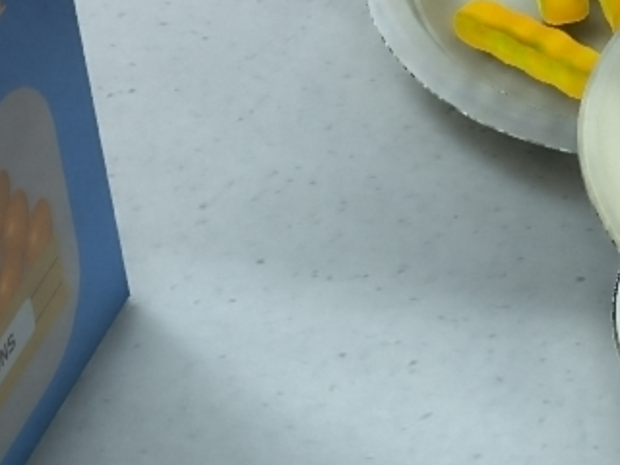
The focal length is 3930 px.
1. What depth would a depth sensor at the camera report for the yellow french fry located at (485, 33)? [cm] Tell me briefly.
Approximately 110.5 cm.
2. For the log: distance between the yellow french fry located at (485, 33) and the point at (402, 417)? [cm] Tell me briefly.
Straight line: 14.5 cm.
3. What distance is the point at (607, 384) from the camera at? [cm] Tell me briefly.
Roughly 100.8 cm from the viewpoint.
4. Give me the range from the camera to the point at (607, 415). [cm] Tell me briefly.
99.9 cm or so.
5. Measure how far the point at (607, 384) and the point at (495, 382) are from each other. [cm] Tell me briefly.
Around 2.9 cm.
